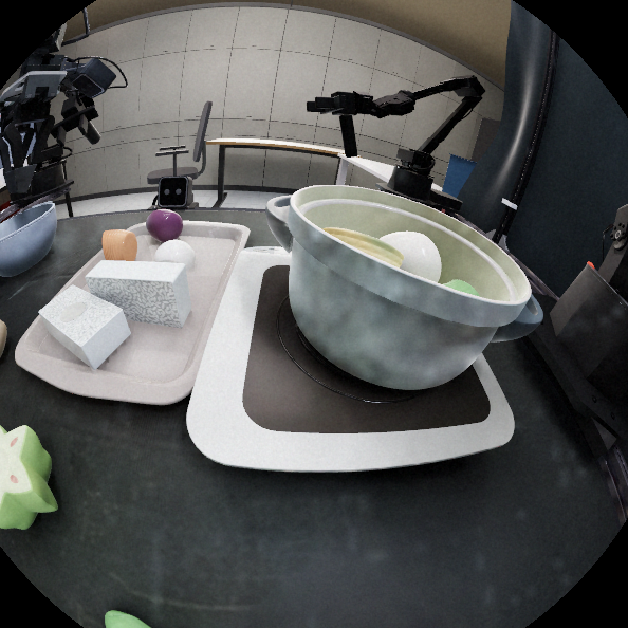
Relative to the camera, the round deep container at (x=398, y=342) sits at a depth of 3.2 in.
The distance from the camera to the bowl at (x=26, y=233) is 5.6 in.
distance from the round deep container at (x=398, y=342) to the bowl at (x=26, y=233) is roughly 13.5 in
